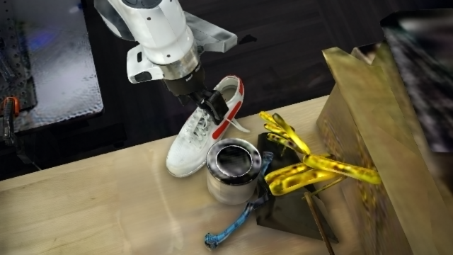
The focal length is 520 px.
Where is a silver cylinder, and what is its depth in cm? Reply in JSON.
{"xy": [231, 196], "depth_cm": 100.3}
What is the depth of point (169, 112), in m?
2.08
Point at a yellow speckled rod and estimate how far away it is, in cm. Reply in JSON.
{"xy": [330, 165], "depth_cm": 87.2}
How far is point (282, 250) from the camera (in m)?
1.04
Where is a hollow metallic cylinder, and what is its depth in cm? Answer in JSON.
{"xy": [245, 163], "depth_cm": 94.3}
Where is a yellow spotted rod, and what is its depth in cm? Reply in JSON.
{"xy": [308, 176], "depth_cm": 88.9}
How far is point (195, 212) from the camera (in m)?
1.06
